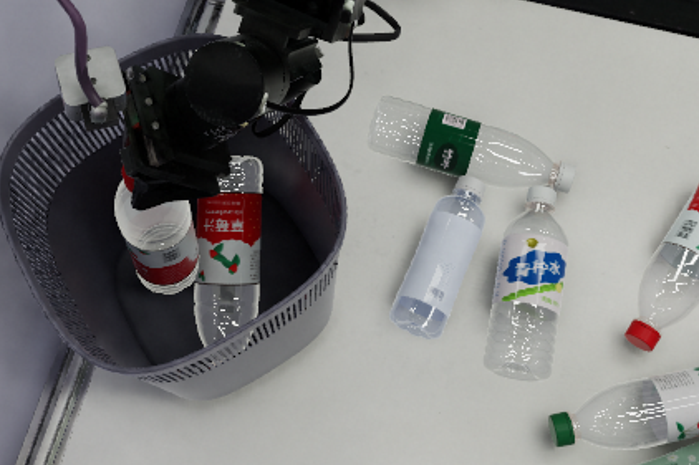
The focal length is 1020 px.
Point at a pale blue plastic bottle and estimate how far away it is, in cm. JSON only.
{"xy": [433, 295], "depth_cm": 101.2}
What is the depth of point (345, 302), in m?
1.068
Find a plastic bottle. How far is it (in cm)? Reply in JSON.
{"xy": [163, 262], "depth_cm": 93.2}
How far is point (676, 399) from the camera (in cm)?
96.4
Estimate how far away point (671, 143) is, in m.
1.134
